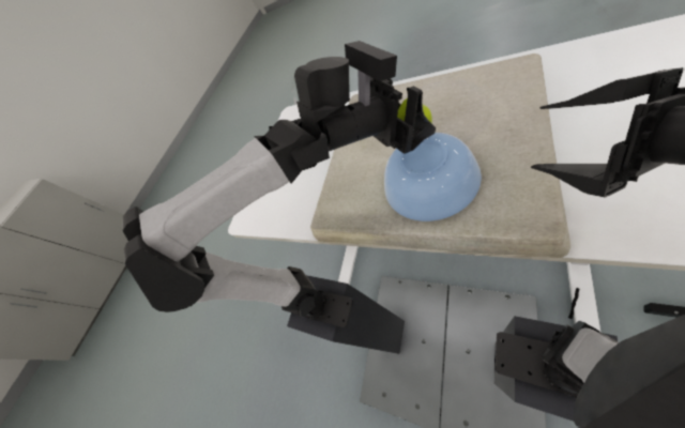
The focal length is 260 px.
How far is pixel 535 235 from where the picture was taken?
43.0 cm

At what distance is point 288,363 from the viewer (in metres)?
1.338

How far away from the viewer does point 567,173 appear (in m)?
0.322

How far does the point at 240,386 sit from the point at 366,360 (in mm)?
739

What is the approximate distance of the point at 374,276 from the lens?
53.93 inches

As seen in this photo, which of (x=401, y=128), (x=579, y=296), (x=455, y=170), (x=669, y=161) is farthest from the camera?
(x=579, y=296)

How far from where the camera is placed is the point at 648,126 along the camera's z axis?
0.260 meters

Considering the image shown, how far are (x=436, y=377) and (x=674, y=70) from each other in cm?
112.3

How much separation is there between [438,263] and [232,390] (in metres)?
1.293

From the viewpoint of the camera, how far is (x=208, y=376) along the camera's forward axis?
150.1 cm

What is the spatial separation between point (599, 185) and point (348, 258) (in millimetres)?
1215

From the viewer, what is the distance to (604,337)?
0.950ft

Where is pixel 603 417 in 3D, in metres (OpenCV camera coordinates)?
(0.136, 0.106, 0.134)

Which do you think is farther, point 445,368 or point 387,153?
point 445,368

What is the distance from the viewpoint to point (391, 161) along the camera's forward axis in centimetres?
53.8

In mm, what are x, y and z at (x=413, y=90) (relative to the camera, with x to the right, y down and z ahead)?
(100, -174, 361)

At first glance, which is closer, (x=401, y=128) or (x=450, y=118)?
(x=401, y=128)

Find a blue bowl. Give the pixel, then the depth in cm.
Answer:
(446, 186), 46.5 cm
